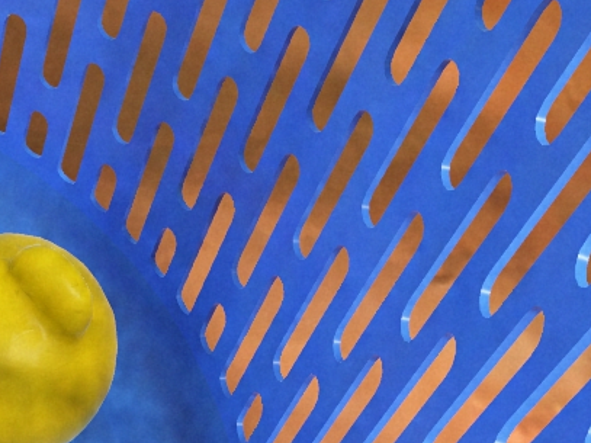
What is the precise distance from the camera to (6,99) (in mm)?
446

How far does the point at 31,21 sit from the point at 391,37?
0.469 ft

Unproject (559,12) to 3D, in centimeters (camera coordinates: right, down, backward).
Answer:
(13.1, -10.4, -60.3)

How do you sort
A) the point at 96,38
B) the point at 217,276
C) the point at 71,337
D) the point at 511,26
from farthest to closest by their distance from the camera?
the point at 96,38
the point at 217,276
the point at 71,337
the point at 511,26

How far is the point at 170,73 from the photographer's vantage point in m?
0.337

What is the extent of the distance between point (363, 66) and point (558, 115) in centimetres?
27.2

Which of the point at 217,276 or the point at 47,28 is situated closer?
the point at 217,276

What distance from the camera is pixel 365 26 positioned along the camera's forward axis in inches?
21.61

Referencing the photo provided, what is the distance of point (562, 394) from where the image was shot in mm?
399

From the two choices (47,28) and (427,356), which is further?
(47,28)

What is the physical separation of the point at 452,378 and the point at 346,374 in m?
0.051

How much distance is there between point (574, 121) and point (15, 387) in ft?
0.450

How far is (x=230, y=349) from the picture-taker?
32.5 centimetres

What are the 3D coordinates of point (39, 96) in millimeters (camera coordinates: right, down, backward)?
(-82, -40, -372)

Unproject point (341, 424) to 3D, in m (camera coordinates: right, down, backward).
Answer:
(0.014, 0.063, -0.366)

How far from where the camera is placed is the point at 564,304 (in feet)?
0.619

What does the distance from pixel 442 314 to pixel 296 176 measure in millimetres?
225

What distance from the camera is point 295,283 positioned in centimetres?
29.7

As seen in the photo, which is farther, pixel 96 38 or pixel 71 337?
pixel 96 38

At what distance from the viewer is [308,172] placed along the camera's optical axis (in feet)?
0.967

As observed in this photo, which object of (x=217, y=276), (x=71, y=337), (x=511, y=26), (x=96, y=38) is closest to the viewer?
(x=511, y=26)

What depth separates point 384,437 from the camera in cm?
36.6
